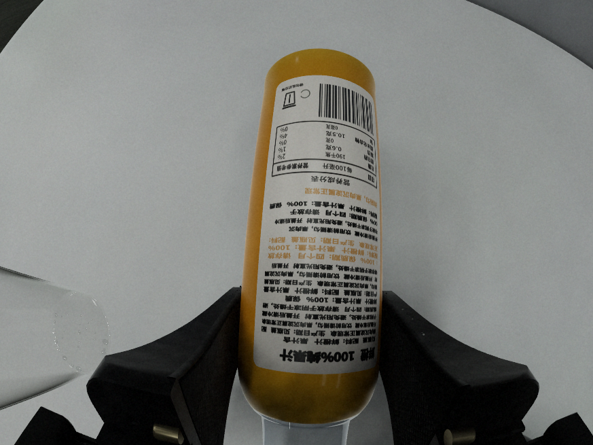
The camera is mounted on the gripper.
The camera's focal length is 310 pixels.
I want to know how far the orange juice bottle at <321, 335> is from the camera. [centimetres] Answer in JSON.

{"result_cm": 8.5}

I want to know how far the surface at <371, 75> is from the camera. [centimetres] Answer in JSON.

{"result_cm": 12.3}

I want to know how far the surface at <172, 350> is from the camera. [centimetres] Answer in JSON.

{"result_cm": 6.8}

